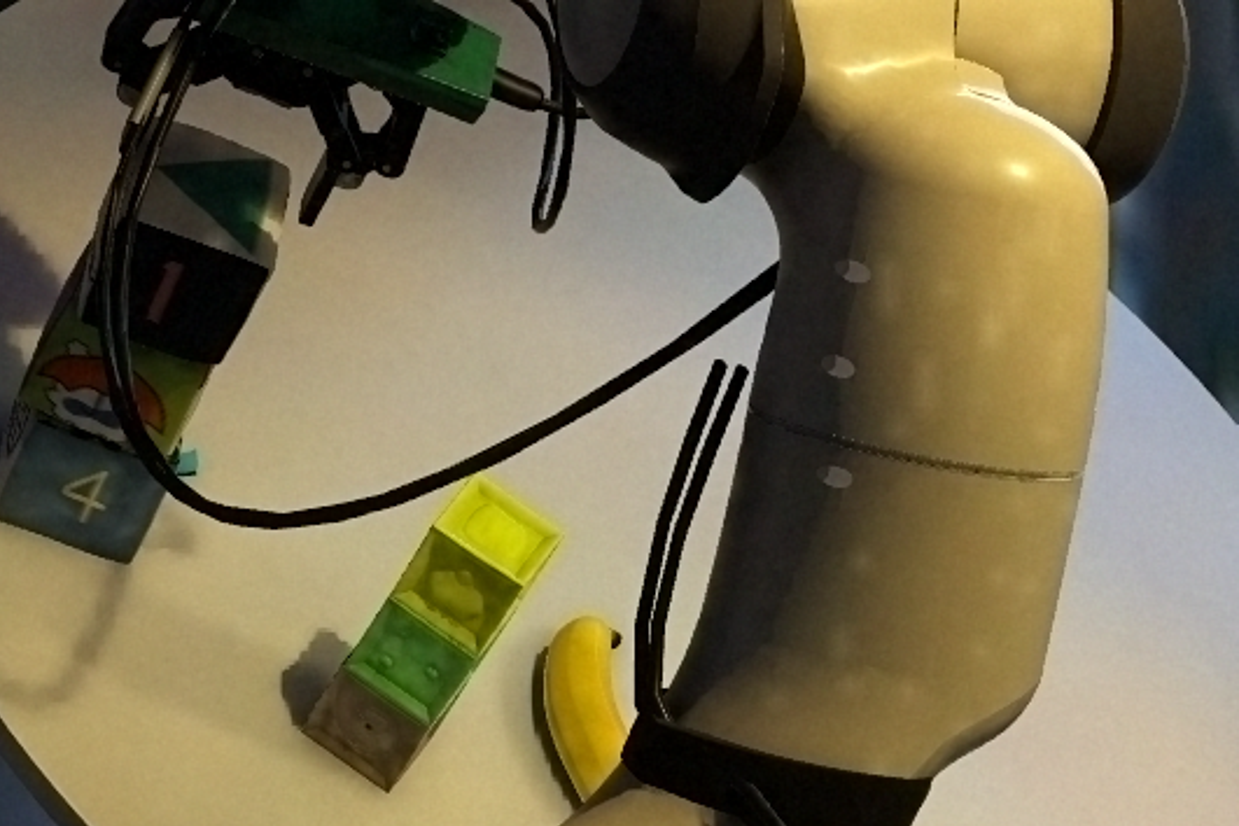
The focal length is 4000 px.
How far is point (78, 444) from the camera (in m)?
2.00
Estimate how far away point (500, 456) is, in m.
1.32
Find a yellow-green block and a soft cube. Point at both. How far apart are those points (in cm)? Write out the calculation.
Yellow-green block: pixel (460, 547), depth ≈ 193.4 cm
Soft cube: pixel (66, 488), depth ≈ 202.2 cm
Offset in the image plane ≈ 20.2 cm
Depth offset = 202.2 - 193.4 = 8.8 cm
Total distance = sqrt(offset in the image plane^2 + depth offset^2) = sqrt(20.2^2 + 8.8^2) = 22.0 cm
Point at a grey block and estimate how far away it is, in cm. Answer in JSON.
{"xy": [332, 724], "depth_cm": 202.5}
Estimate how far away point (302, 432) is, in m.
2.20
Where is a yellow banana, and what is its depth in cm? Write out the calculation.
Location: (579, 687)
Opposite edges: (546, 711), (617, 707)
Size in pixels = sqrt((617 - 546)^2 + (711 - 707)^2) = 71 px
Actual size ≈ 3.8 cm
Depth = focal length * actual size / size in pixels = 4000 * 3.8 / 71 = 214.1 cm
